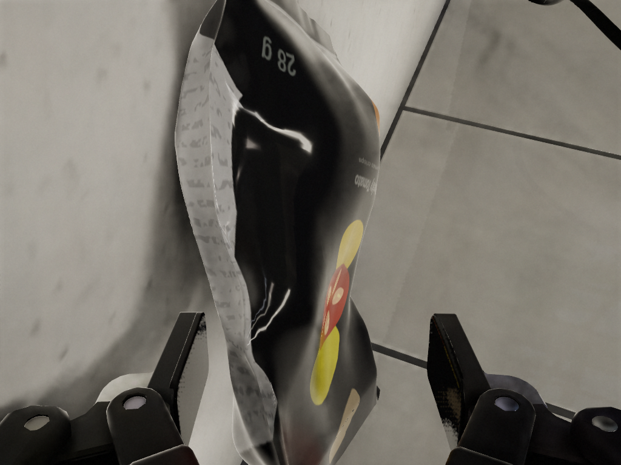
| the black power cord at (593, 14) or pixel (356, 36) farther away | the black power cord at (593, 14) |
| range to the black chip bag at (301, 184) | 0.154 metres |
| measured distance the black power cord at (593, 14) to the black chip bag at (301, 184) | 0.312 metres |
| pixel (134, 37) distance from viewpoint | 0.129 metres |
